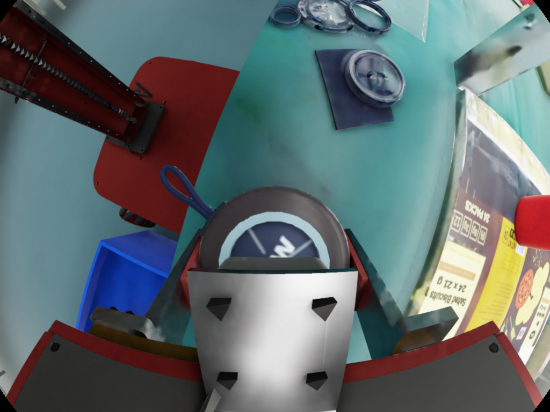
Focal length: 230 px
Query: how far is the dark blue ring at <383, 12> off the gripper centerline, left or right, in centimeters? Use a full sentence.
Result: Measured sideways from the fingers, the position of the dark blue ring at <383, 12> is 14.4 cm right.
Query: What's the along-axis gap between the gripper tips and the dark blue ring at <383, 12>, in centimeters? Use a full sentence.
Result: The forward distance from the fingertips along the gripper's pointing direction to the dark blue ring at <383, 12> is 17.9 cm.
